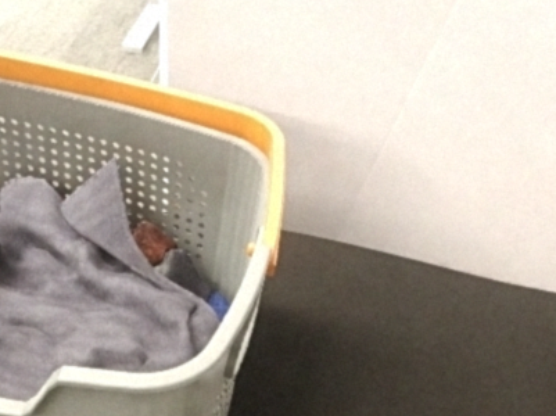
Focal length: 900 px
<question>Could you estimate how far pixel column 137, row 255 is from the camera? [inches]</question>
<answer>25.4</answer>
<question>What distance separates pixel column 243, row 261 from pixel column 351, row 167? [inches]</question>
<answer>6.6</answer>
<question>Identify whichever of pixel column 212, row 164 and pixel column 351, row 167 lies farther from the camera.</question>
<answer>pixel column 351, row 167</answer>
